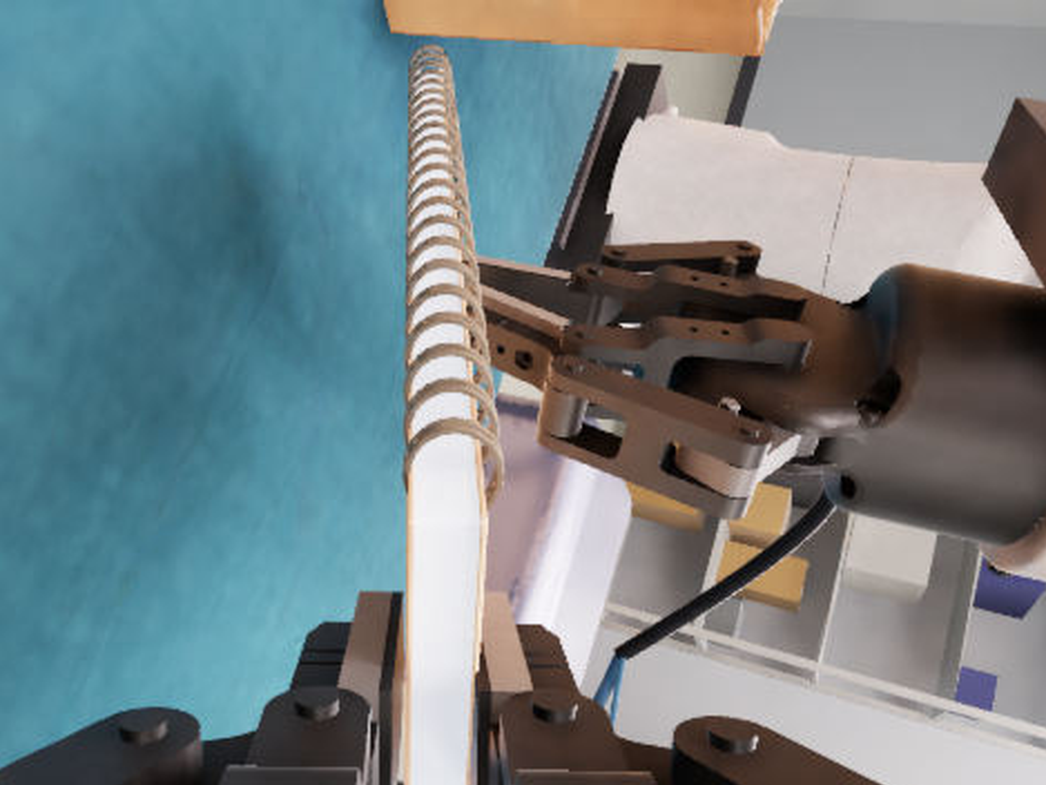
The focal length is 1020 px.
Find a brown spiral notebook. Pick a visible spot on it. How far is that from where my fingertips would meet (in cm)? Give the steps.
Where the fingertips would meet: pixel (432, 670), depth: about 15.2 cm
Brown spiral notebook: pixel (442, 369), depth: about 14.6 cm
Forward = object depth - fingertip depth = 14.6 - 15.2 = -0.6 cm
Right of the fingertips: about 0.1 cm
Down from the fingertips: about -4.5 cm
Straight-line distance = sqrt(forward^2 + right^2 + down^2) = sqrt((-0.6)^2 + 0.1^2 + (-4.5)^2) = 4.5 cm
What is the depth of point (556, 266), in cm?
69.4
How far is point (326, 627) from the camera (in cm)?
15.0
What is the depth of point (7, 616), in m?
0.28
